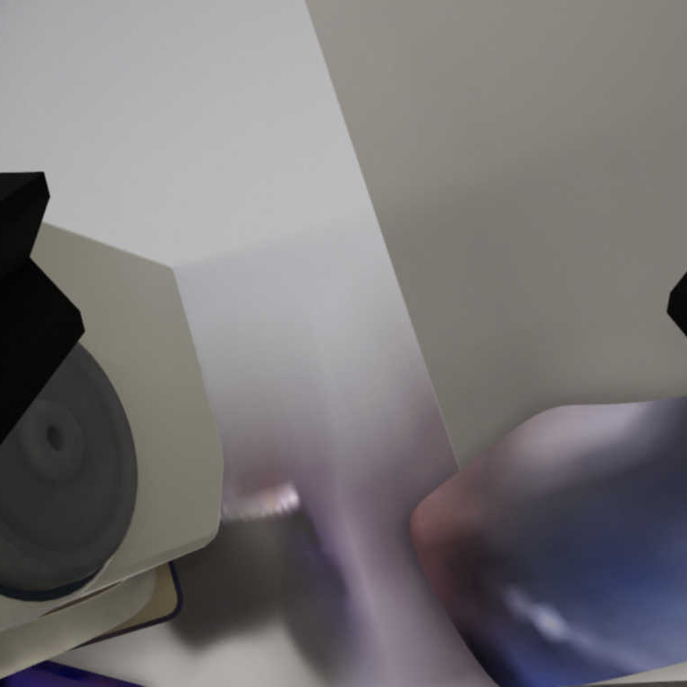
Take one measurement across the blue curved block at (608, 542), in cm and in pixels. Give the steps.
True size ≈ 12.2 cm
Opposite edges: (562, 406), (651, 670)
Size in the image = √((651 − 562)² + (670 − 406)²) = 279 px
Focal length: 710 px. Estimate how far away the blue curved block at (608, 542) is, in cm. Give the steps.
Distance from the camera = focal length × true size ÷ size in the image = 710 × 12.2 ÷ 279 = 31.0 cm
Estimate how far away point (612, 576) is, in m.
0.310
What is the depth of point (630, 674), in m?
0.319
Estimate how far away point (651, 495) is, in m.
0.311
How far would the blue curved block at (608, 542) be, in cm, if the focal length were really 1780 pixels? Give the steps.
Distance from the camera = focal length × true size ÷ size in the image = 1780 × 12.2 ÷ 279 = 77.8 cm
